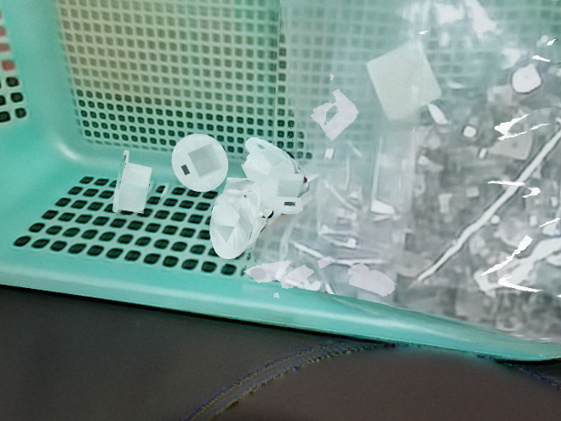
**Question:** How much distance separates the camera from the point at (192, 245), in cm?
**Answer:** Approx. 21.3 cm.

**Question:** How much distance separates the camera from the white housing at pixel (226, 227), in cm?
**Answer:** Approx. 21.6 cm.

**Question:** How much distance separates the camera from the point at (186, 204), in cm?
**Answer:** Approx. 24.1 cm.

